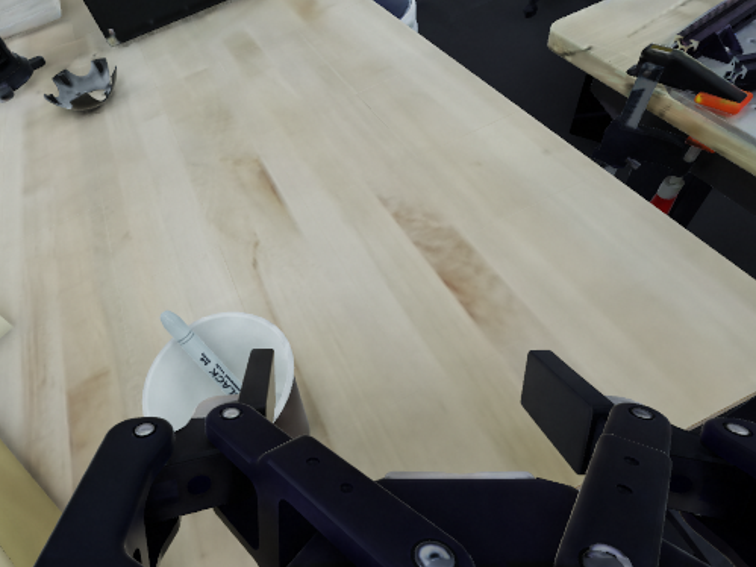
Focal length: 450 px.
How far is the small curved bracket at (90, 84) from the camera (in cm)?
65.7
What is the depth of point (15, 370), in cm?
42.4
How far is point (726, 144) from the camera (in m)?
0.430
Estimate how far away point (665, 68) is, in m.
0.445
